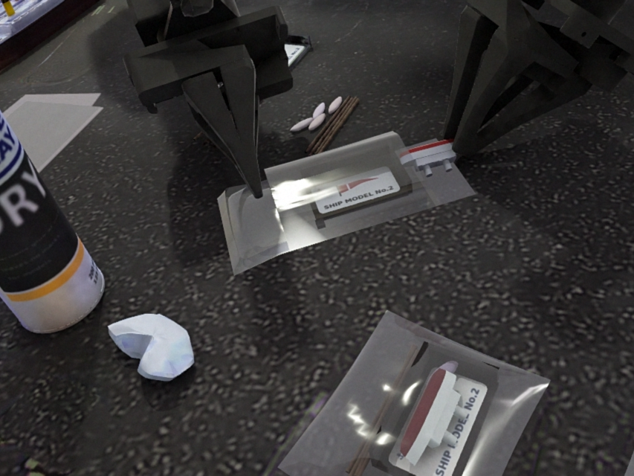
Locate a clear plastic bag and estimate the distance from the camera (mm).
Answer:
(377, 175), 367 mm

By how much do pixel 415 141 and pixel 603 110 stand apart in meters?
0.122

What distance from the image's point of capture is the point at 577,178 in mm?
372

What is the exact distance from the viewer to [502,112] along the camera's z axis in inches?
16.89

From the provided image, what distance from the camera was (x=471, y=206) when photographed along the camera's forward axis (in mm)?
371

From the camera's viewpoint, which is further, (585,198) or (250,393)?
(585,198)

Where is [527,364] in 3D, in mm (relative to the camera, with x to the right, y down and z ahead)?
(97, 59, 292)

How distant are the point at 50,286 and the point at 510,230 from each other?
10.07 inches

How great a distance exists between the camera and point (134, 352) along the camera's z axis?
333mm

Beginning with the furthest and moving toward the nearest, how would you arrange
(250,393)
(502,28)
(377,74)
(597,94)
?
(377,74) > (597,94) > (502,28) > (250,393)

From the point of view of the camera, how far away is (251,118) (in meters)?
0.375

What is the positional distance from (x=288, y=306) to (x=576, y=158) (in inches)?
7.83

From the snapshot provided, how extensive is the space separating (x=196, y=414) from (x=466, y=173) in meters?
0.217

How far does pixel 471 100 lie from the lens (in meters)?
0.361

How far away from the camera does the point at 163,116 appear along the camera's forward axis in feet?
1.647

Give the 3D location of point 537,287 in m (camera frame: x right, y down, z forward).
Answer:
(0.112, 0.025, 0.322)

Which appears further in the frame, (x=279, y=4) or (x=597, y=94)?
(x=279, y=4)

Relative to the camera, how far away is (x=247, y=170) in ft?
1.245
